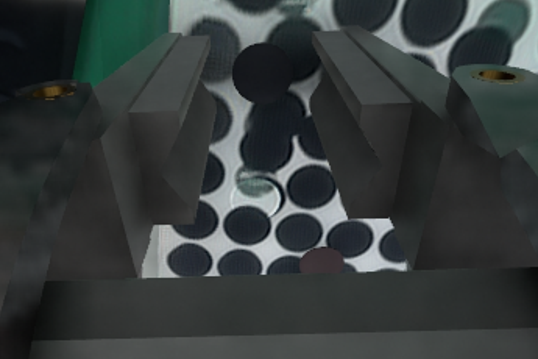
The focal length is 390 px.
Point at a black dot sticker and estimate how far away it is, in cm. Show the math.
Position in the image: (265, 71)
Edges: (262, 42), (262, 104)
Apparent size = 104 - 42 = 62 px
Actual size ~ 1.7 cm
Depth = focal length * actual size / apparent size = 390 * 1.7 / 62 = 10.7 cm
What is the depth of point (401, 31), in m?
0.111
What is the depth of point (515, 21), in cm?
11.0
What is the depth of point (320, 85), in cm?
11.0
